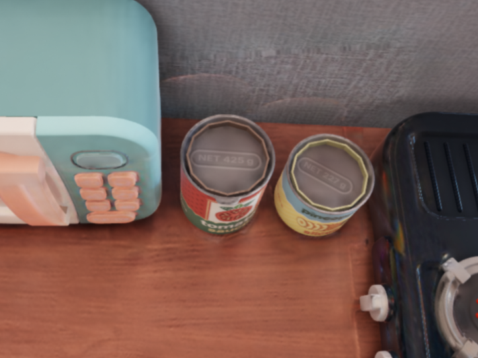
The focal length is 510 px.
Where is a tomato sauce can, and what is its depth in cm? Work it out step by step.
Pixel: (224, 220)
Edges: (180, 195), (255, 212)
Size in pixels = √((255 − 180)² + (212 − 195)²) = 77 px
Real size ≈ 6.0 cm
Distance = focal length × real size ÷ size in pixels = 510 × 6.0 ÷ 77 = 39.7 cm
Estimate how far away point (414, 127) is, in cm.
41.1
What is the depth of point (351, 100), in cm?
43.8
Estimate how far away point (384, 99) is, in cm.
43.4
